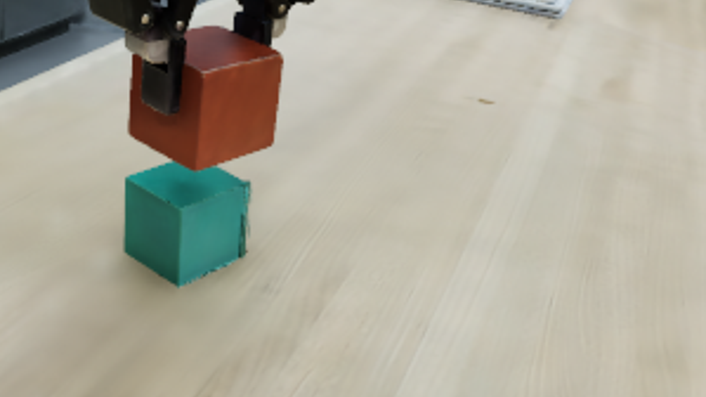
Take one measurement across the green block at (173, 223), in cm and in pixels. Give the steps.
True size ≈ 6.3 cm
Edges: (125, 221), (250, 228)
Size in the image = √((250 − 125)² + (228 − 221)²) = 125 px
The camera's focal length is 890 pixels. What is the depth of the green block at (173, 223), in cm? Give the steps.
Depth = focal length × true size ÷ size in the image = 890 × 6.3 ÷ 125 = 44.9 cm
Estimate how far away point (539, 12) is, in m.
1.042
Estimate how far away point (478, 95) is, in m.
0.769
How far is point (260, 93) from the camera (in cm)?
43.0
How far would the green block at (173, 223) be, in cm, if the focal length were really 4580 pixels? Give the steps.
Depth = focal length × true size ÷ size in the image = 4580 × 6.3 ÷ 125 = 230.8 cm
